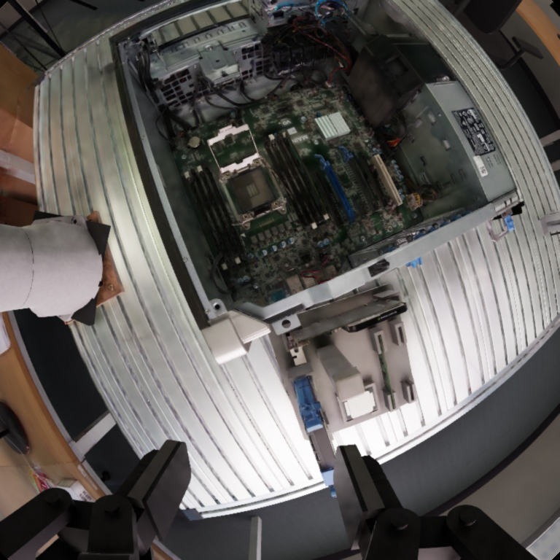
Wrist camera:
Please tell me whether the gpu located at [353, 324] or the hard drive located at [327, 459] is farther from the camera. The gpu is further.
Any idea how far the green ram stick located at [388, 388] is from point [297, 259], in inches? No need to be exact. 10 inches or so.
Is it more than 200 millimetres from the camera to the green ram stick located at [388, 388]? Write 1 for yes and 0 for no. 1
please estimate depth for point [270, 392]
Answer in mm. It's 405 millimetres away.
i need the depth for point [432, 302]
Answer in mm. Approximately 414 millimetres.
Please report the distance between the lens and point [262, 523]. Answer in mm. Approximately 1267 millimetres.
